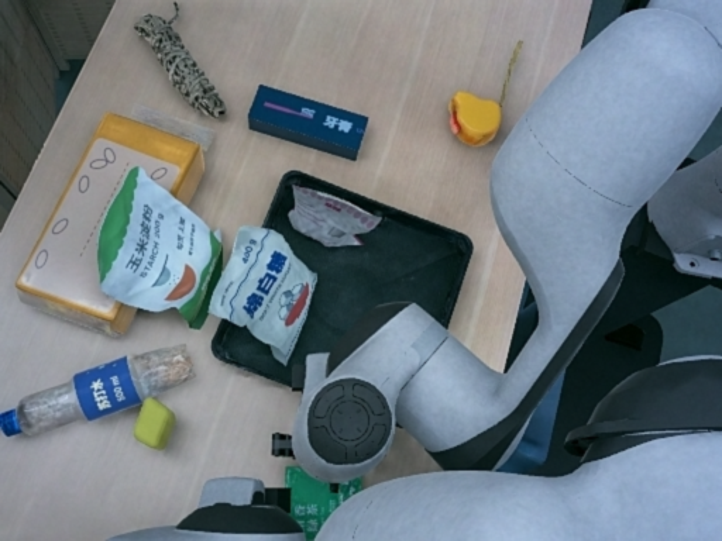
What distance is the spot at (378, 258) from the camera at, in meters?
1.004m
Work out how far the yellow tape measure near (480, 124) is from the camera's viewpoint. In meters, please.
1.048m
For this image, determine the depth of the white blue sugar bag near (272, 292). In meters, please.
0.867m
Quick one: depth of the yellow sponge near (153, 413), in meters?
0.846m
